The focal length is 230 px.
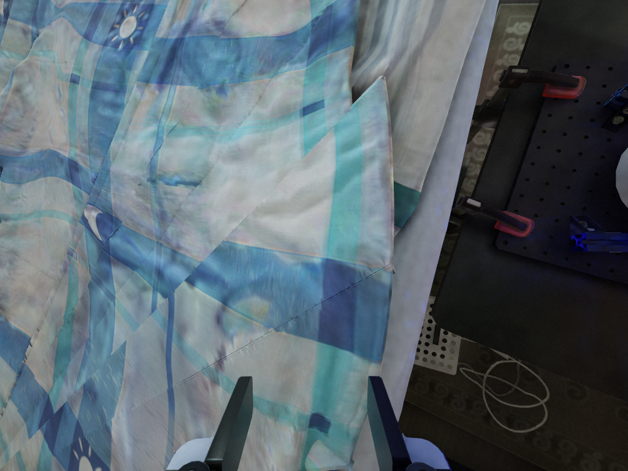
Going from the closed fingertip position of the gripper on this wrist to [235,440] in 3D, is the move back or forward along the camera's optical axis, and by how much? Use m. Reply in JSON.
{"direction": "back", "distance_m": 0.029}

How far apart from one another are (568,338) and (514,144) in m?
0.30

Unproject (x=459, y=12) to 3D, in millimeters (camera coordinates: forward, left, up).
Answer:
(182, -116, 178)

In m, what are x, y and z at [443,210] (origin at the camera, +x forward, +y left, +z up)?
(0.215, -0.122, 0.023)

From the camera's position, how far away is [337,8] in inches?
7.63

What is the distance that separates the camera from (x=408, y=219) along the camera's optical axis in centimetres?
21.0

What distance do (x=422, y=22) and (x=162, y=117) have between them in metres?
0.28

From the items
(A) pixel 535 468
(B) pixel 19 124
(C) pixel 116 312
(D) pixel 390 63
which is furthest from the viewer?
(A) pixel 535 468

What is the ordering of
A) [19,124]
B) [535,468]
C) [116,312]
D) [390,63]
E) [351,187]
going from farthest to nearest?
[535,468] → [19,124] → [116,312] → [390,63] → [351,187]

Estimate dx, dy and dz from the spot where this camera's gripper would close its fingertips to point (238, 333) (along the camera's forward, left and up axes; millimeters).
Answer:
(69, 59, -2)

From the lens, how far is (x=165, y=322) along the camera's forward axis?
0.23 meters

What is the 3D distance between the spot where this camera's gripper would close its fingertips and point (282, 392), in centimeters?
7.6

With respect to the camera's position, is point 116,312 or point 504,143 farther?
point 504,143

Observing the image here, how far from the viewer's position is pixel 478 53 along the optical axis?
0.692ft

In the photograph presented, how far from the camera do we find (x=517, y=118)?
0.37 m

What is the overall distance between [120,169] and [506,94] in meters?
0.59

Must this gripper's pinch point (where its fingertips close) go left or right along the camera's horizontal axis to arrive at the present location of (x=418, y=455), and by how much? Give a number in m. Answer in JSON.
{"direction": "right", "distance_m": 0.037}

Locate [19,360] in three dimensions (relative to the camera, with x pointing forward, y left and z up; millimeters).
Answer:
(331, 429, -182)

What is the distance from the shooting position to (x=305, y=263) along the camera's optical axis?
6.73 inches

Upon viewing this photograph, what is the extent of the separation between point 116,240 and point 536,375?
1.57 m

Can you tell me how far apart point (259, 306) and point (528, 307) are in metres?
0.41

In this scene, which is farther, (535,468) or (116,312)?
(535,468)

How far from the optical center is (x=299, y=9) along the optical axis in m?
0.22

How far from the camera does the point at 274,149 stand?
0.20 metres

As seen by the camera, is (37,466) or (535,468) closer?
(37,466)

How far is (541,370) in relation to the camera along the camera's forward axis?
3.360ft

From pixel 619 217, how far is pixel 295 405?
1.595ft
